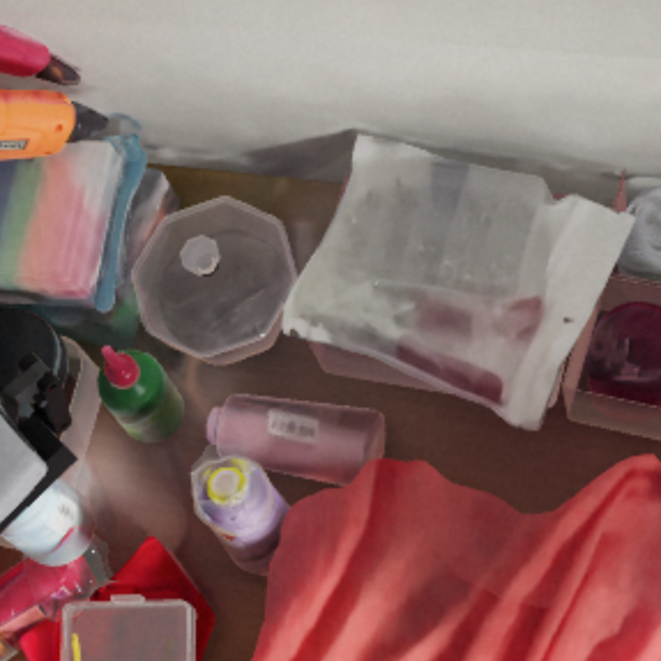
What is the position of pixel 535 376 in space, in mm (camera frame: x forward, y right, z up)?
(1144, 131, -30)

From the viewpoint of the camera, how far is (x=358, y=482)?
1.150m

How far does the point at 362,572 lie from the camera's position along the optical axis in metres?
1.101

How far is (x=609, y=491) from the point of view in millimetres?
1107

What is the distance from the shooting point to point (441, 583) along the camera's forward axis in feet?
3.566

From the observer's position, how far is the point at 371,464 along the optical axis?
115.9cm

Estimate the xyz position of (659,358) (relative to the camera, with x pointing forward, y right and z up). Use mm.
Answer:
(1175, 214, -19)

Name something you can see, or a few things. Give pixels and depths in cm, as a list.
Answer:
- white packet (457, 245): 118.1 cm

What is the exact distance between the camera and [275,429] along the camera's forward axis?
120.2 cm

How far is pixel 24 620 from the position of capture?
119.0 centimetres

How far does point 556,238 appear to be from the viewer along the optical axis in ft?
3.857
